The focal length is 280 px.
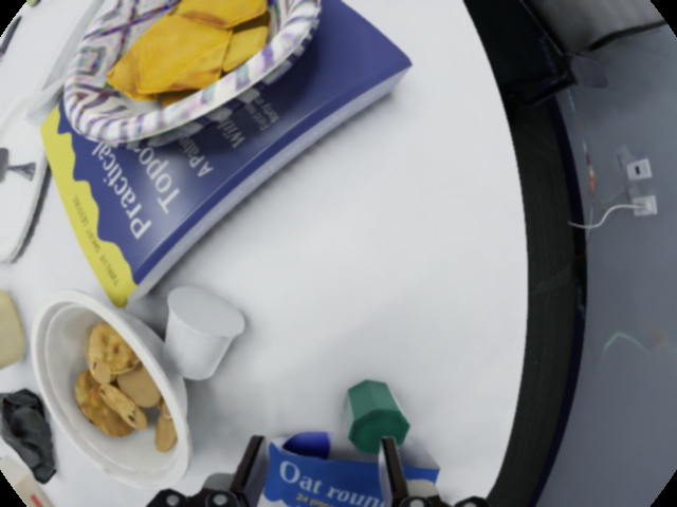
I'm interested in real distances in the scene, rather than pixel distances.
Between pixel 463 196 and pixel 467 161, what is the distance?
2.9cm

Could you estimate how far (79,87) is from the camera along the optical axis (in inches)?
3.21

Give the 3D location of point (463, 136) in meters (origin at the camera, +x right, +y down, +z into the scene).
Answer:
(0.098, -0.091, 0.188)

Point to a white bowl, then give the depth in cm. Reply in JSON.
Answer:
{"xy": [124, 456], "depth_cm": 13.0}

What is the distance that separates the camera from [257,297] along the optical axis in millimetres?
179

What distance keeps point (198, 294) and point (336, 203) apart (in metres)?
0.109

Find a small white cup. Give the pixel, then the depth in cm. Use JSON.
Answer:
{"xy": [200, 333], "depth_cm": 13.1}

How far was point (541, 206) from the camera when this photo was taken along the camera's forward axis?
998 mm

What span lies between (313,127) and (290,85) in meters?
0.030

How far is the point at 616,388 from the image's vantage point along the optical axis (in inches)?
27.00

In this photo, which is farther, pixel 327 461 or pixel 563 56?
pixel 563 56

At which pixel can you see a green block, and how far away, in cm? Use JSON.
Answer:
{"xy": [366, 408], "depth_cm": 15.0}

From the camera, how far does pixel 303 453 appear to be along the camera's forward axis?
0.181 metres

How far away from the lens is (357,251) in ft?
0.601

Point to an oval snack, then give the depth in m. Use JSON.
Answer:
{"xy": [134, 414], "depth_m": 0.148}

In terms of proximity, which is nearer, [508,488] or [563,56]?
[563,56]

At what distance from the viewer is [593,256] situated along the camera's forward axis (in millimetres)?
891

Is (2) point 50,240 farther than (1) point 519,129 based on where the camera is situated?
No

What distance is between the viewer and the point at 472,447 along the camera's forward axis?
19.3 cm

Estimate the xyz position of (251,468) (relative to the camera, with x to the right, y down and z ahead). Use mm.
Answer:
(-35, 88, 85)

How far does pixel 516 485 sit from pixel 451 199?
1.994m

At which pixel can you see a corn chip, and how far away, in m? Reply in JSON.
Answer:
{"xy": [193, 49], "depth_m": 0.103}
